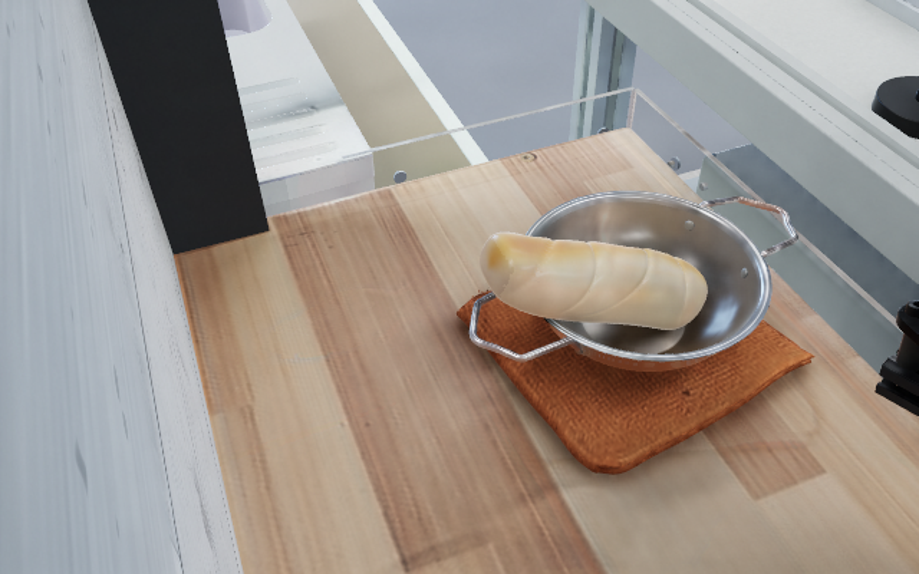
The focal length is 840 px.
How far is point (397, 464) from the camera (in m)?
0.301
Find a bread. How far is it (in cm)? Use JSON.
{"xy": [593, 274], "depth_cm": 29.6}
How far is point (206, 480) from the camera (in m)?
0.235
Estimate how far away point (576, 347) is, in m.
0.299
